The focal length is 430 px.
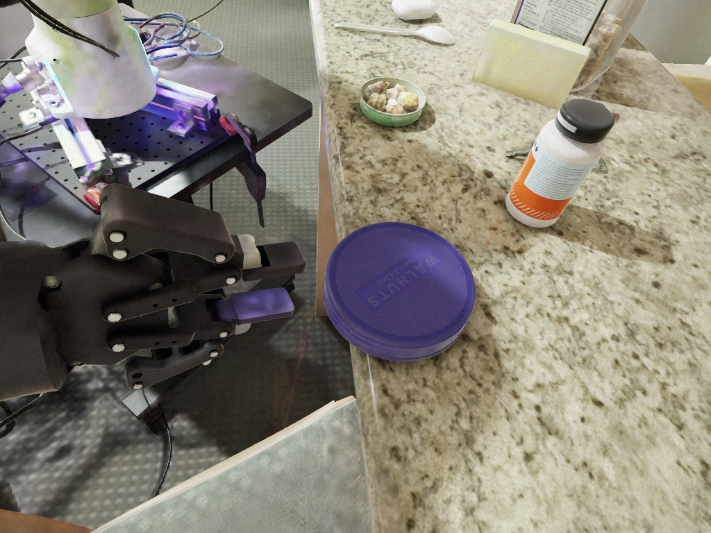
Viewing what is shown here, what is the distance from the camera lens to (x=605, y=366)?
0.315 m

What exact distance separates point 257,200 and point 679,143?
67.4 cm

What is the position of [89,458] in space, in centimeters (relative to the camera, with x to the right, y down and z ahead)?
(-69.3, 50.1, 111.0)

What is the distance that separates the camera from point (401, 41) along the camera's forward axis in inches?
22.99

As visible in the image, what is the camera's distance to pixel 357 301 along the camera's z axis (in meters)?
0.302

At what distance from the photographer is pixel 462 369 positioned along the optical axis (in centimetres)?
30.3

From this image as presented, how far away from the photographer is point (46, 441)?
3.688 ft

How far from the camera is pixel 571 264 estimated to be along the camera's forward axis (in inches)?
14.61

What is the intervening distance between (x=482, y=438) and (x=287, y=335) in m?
1.139

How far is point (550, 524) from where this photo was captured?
0.250 meters

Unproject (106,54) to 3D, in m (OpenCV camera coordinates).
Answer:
(-0.357, -0.304, 0.611)

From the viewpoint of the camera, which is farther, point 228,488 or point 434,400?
point 228,488

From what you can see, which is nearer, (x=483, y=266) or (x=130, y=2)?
(x=483, y=266)

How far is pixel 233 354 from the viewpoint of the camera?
4.308 ft

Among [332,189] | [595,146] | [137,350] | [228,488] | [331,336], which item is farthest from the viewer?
[331,336]

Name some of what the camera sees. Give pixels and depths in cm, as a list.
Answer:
- white spoon (446,37): 58.4 cm
- yellow sponge (535,72): 49.8 cm

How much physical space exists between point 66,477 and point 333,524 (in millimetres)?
930

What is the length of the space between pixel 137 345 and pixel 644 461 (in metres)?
0.319
